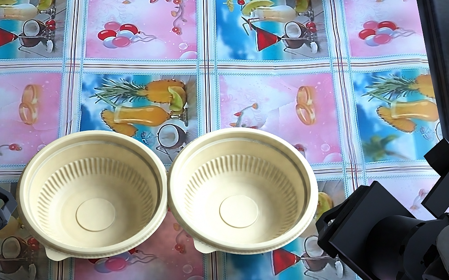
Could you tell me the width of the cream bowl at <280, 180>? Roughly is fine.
0.15 metres.

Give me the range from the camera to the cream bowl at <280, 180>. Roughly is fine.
1.17 metres.

